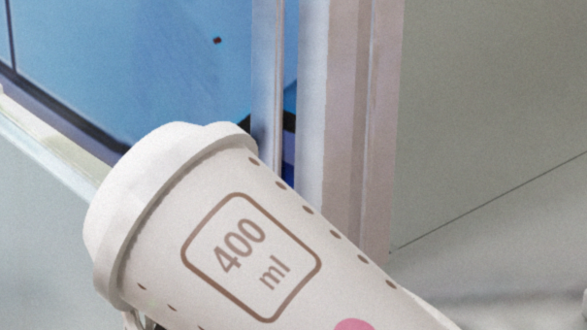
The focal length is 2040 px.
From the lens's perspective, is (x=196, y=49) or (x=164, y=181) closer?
(x=164, y=181)

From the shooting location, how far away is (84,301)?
0.88 meters

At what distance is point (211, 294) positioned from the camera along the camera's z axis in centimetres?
73.0

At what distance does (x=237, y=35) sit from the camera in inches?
33.57

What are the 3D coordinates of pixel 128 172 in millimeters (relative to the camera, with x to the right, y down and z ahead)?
(-60, 3, 747)

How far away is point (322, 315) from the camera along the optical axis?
71.9cm

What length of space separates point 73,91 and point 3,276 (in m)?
0.11

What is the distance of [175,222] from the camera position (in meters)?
0.73

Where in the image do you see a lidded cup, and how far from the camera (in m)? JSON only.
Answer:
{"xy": [246, 296], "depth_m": 0.725}

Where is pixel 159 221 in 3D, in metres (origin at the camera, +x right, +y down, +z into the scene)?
(-0.048, 0.020, 0.736)

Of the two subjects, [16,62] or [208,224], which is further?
[16,62]

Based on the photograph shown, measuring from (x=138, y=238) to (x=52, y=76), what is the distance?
0.26m

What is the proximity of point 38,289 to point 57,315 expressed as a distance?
20mm

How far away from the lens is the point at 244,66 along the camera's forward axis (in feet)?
2.82

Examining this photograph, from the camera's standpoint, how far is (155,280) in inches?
29.14

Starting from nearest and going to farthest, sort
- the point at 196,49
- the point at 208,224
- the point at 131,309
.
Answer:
the point at 208,224 → the point at 131,309 → the point at 196,49

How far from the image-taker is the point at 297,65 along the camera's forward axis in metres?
0.83

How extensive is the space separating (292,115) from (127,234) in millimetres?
136
